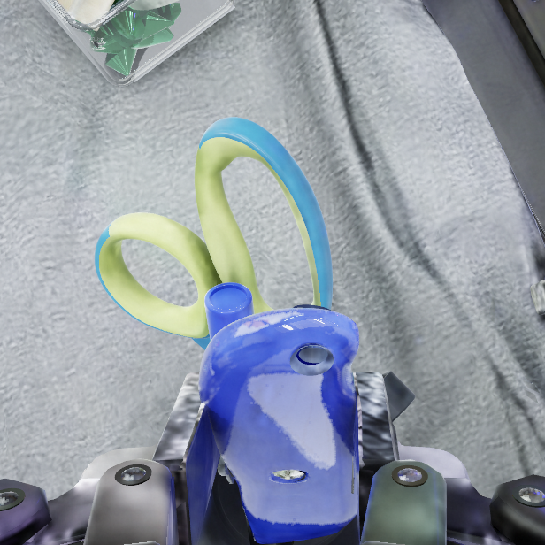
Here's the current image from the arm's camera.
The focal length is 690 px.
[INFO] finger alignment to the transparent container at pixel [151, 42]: left 7.8 cm, up 8.1 cm
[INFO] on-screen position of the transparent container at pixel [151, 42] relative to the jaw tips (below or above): above
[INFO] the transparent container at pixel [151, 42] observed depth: 35.3 cm
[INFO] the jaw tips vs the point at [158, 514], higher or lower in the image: higher
